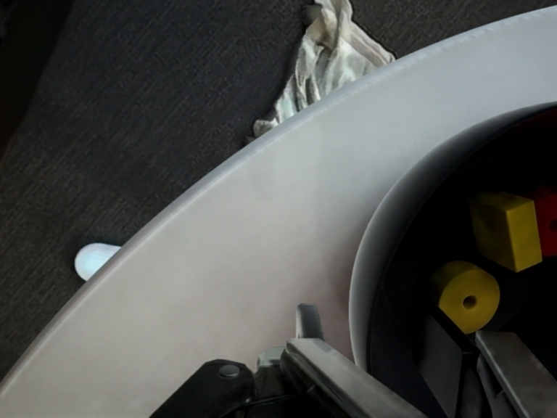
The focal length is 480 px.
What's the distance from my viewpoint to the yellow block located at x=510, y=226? Roughly 21.9 centimeters.
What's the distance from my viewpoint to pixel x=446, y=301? Roughly 23.8 centimeters.
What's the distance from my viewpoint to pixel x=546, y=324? Roughly 26.7 centimeters.
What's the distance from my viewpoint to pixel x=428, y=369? Roughly 15.4 centimeters.
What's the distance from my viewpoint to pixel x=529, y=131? Roughly 22.0 centimeters.
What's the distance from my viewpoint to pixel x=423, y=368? Roughly 15.8 centimeters.
